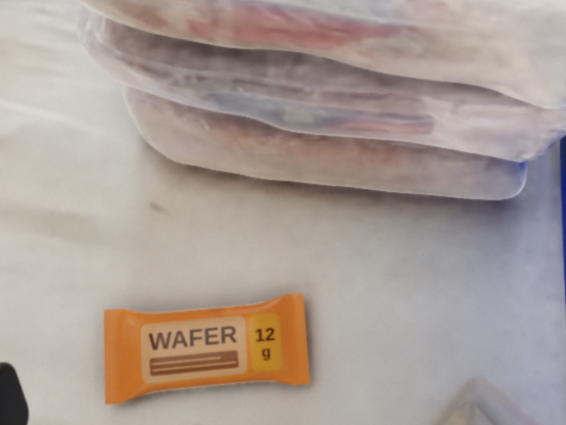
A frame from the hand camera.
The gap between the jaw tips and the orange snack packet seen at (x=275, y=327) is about 22.3 centimeters.
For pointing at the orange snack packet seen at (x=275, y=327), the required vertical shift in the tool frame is down.
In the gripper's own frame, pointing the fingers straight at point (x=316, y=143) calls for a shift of 2.3 centimeters left and 3.9 centimeters down.
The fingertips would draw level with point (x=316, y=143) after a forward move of 20.2 centimeters.
